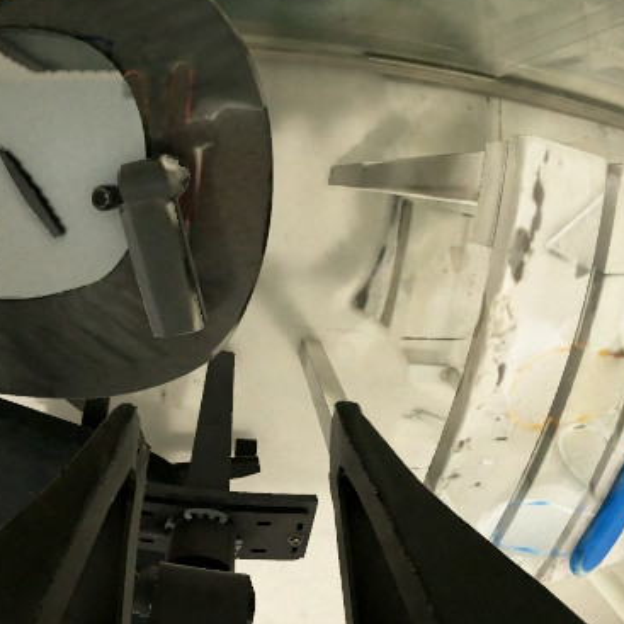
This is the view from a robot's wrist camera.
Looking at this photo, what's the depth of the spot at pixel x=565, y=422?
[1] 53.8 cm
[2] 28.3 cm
2
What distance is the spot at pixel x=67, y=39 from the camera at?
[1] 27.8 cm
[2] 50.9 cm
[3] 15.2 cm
1
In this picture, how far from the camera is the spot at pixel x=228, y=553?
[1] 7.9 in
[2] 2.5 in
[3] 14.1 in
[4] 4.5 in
3
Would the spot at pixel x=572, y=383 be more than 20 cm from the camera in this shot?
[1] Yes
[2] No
1
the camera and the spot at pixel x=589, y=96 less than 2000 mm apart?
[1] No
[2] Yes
2
